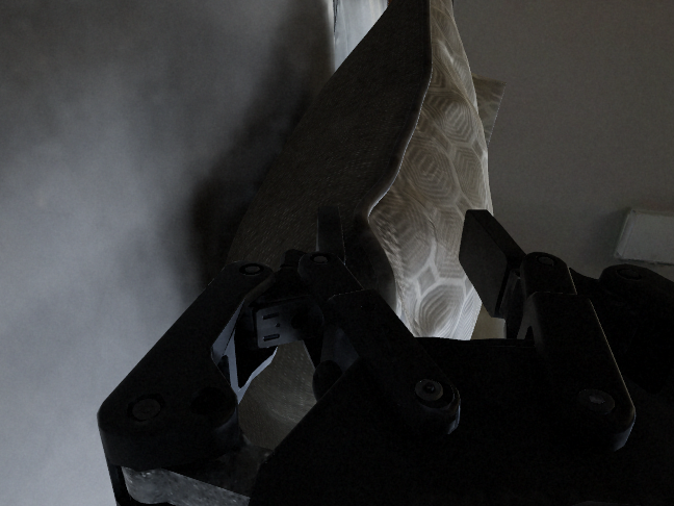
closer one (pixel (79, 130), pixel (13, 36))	pixel (13, 36)
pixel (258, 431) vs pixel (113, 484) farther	pixel (258, 431)
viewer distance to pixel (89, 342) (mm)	142
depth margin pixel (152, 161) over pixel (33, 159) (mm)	57
